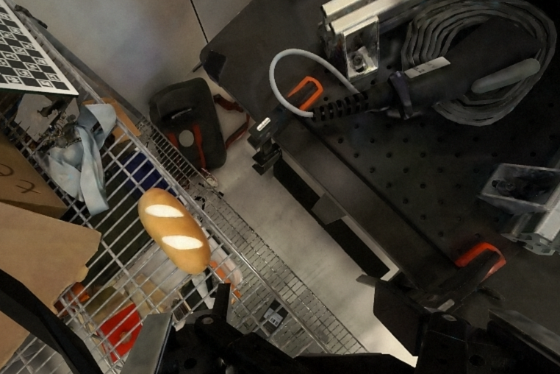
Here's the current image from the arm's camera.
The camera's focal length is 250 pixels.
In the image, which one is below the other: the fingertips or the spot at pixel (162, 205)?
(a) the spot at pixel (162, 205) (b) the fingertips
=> (b)
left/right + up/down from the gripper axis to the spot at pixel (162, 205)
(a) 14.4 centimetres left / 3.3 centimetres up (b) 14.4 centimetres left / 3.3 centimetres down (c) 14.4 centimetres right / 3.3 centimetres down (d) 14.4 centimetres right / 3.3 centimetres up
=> (a)
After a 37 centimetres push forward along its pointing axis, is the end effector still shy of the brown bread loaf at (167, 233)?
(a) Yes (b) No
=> (b)
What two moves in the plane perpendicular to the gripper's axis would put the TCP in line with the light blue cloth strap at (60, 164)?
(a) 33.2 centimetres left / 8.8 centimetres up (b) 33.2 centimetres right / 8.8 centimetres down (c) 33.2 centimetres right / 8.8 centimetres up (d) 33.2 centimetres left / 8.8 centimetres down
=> (a)
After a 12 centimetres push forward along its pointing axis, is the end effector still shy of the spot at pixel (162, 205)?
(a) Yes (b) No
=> (a)
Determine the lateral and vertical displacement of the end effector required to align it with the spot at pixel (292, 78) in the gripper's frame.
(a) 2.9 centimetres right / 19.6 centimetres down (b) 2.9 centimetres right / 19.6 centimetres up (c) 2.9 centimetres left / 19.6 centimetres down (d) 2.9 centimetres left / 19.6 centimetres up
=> (b)
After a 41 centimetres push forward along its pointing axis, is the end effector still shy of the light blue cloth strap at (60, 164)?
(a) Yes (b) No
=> (b)
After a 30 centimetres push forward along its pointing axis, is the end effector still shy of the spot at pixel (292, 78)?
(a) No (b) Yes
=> (a)
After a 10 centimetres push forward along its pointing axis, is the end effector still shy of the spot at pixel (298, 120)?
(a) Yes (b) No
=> (a)
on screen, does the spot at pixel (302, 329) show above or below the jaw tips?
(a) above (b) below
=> (b)
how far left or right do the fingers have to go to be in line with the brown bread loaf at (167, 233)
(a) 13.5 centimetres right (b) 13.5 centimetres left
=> (b)
